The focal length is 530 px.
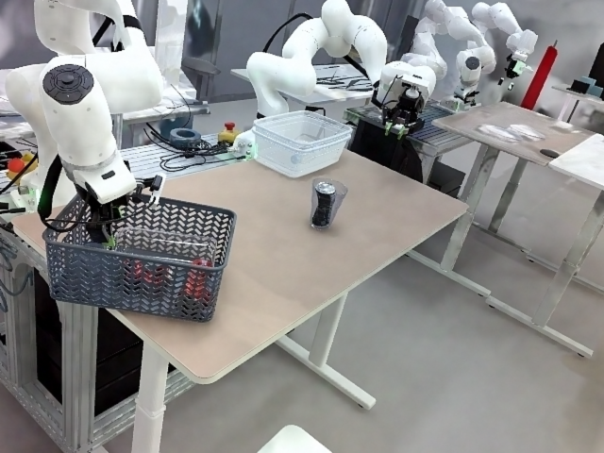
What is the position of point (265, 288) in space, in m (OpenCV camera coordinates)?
(-0.075, 0.128, 1.092)

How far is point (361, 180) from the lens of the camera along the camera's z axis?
173.7 centimetres

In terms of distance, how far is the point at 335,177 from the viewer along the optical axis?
1.709 meters

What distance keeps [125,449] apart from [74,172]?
1165 mm

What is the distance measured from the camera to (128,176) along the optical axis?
2.766 feet

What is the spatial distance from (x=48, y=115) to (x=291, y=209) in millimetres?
769

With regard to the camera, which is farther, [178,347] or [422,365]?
[422,365]

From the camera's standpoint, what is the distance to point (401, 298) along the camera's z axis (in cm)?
276.0

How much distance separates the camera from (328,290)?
1136mm

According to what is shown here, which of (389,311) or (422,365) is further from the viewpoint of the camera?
(389,311)

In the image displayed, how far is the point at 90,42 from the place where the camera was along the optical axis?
119.6 centimetres

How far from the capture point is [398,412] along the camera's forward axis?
2.048 meters

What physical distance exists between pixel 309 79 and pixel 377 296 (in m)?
1.325

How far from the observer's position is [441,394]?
7.192 feet

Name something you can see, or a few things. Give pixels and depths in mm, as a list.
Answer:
- clear plastic cup (327, 202): 1315 mm
- emergency stop button (226, 136): 2040 mm
- clear plastic container (273, 156): 1619 mm
- blue-grey basket (141, 294): 916 mm

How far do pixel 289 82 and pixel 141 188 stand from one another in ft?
3.365

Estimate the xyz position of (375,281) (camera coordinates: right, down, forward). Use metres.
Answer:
(0.396, 0.299, 2.850)

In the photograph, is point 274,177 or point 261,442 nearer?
point 274,177
